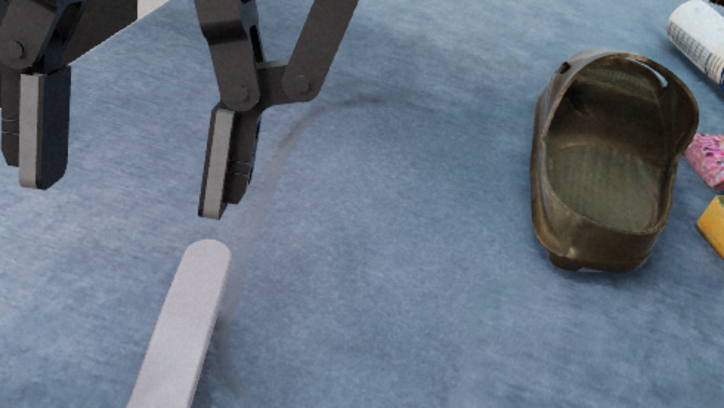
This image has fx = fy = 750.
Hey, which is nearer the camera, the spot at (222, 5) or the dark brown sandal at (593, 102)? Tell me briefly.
Looks like the spot at (222, 5).
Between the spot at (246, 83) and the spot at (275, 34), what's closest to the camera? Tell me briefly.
the spot at (246, 83)
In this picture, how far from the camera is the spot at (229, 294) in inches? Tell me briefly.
Depth: 15.3 in.
